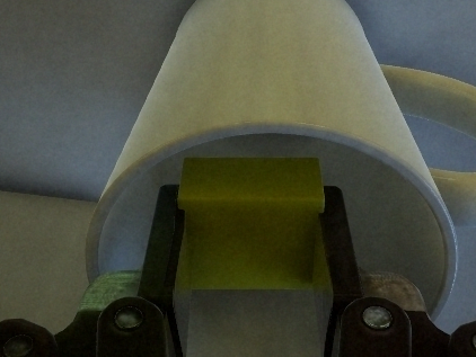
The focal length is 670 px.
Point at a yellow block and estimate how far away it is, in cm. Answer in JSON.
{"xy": [249, 239], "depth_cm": 15.2}
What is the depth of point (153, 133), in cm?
13.9
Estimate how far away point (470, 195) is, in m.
0.16
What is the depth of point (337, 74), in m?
0.15
